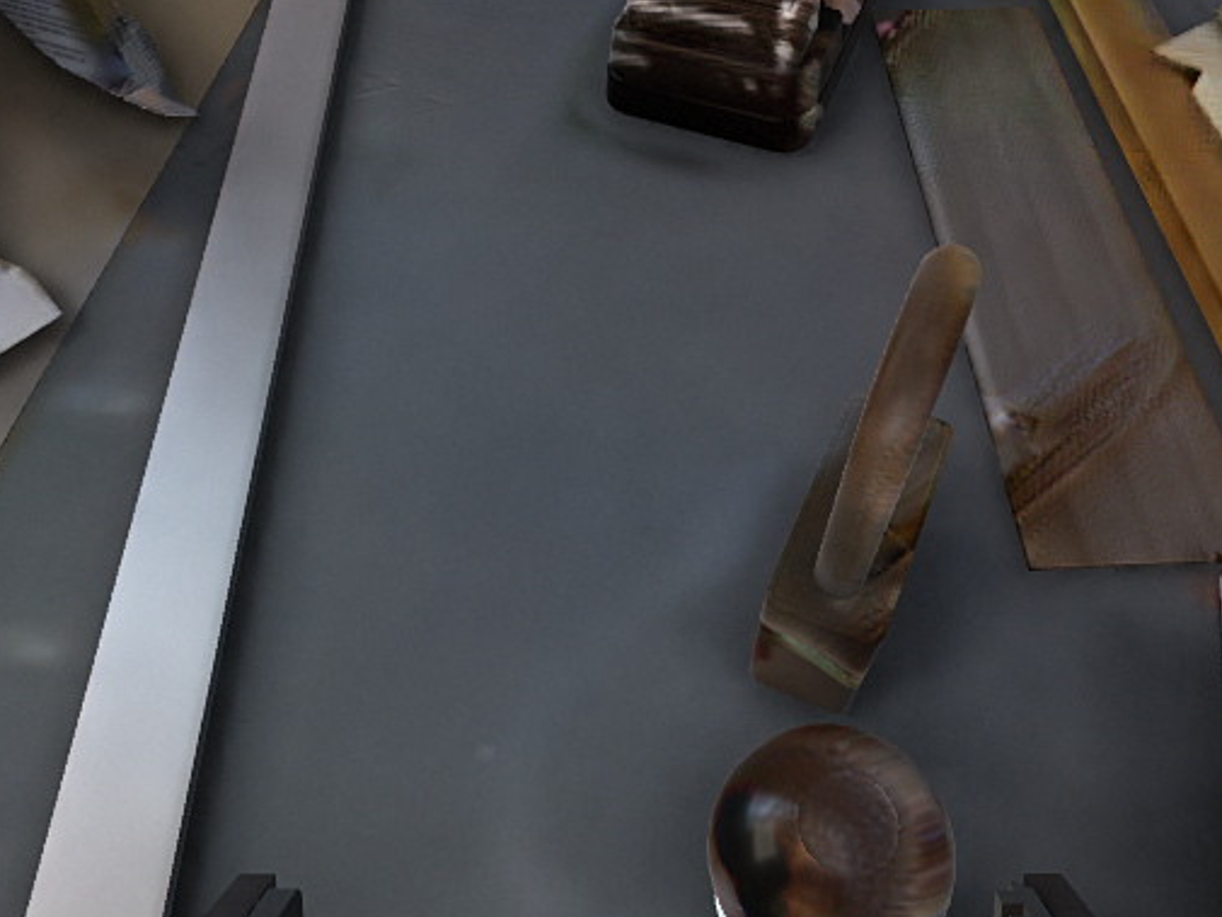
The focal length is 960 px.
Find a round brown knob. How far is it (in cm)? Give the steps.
Location: (826, 872)
Edge pixels: (709, 855), (955, 855)
Apparent span = 955 - 709 = 246 px
Actual span ≈ 3.5 cm
Depth = focal length * actual span / apparent span = 960 * 3.5 / 246 = 13.7 cm
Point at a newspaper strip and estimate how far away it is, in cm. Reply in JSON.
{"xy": [66, 27], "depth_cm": 30.8}
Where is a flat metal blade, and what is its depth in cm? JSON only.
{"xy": [1053, 235], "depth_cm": 26.9}
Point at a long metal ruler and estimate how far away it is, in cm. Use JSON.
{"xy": [139, 741], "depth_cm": 18.8}
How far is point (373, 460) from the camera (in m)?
0.23
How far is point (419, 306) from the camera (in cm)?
25.7
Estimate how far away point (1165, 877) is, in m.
0.18
